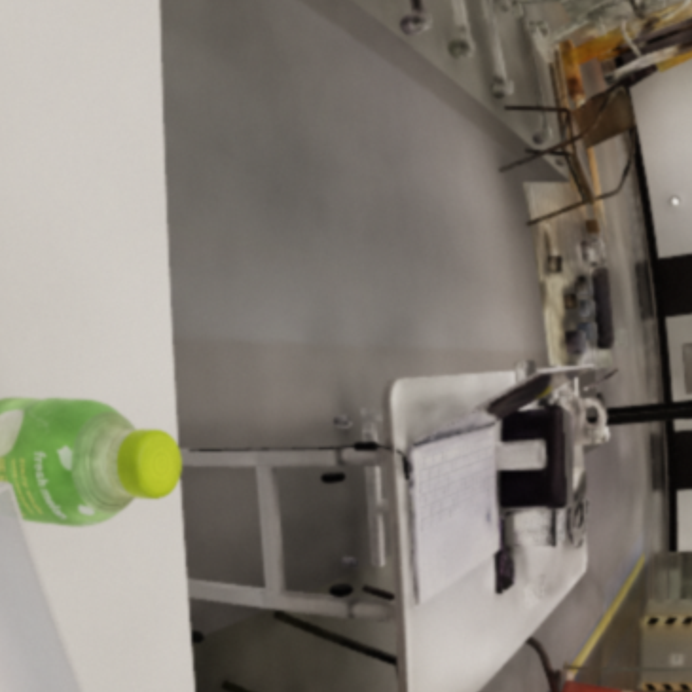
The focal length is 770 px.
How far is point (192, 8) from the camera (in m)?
1.957
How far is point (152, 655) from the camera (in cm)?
51.0
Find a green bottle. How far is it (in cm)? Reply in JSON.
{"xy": [25, 435], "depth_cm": 34.0}
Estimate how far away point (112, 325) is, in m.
0.527
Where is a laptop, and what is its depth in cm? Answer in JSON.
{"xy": [440, 545], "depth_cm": 113.4}
